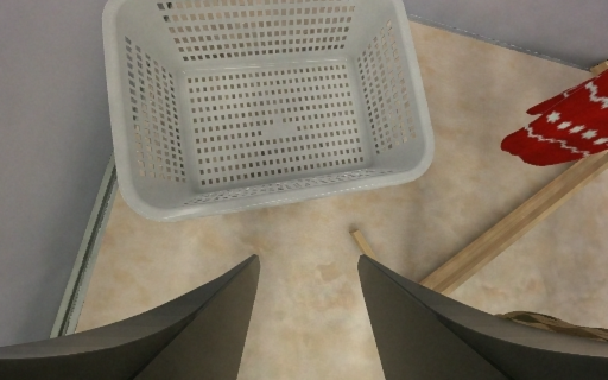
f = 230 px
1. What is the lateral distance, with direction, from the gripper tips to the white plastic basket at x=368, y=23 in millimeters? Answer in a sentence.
My estimate is 90 mm to the right.
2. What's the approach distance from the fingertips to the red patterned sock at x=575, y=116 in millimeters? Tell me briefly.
152 mm.
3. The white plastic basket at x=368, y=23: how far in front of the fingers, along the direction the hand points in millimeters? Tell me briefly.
About 333 mm along the axis.
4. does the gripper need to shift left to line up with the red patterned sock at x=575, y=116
No.
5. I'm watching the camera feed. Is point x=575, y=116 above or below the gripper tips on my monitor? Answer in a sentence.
In the 2D image, point x=575, y=116 is above the gripper tips.
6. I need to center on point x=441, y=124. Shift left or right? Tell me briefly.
Looks like right.
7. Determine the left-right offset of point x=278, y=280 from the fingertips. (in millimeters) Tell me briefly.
41 mm to the left to line up with point x=278, y=280.
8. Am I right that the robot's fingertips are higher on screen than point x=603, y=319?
Yes.
